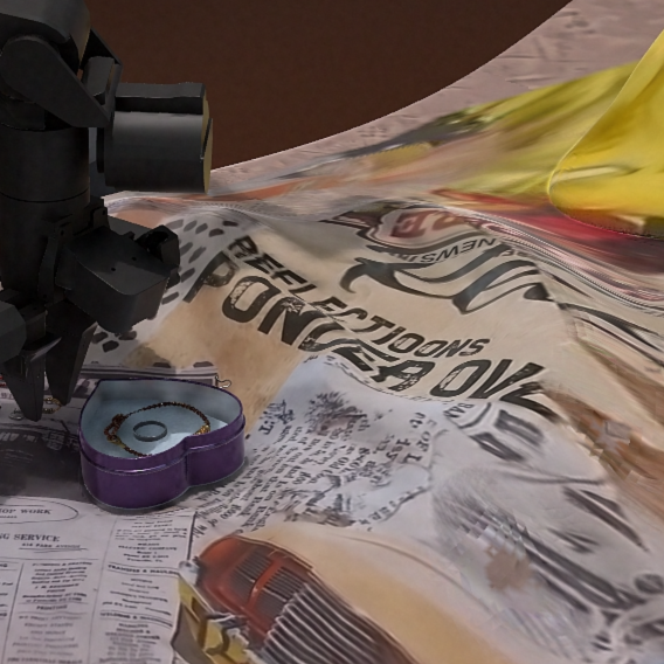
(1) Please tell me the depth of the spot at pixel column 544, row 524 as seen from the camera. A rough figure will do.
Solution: It's 1.6 m away.
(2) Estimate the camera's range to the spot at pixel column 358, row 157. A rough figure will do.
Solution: The camera is 2.1 m from the spot at pixel column 358, row 157.
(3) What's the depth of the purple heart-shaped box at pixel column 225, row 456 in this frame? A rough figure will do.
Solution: Close to 1.7 m.
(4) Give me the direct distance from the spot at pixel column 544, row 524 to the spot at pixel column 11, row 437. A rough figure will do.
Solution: Looks like 0.4 m.
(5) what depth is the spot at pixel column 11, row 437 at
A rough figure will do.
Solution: 1.7 m or so.
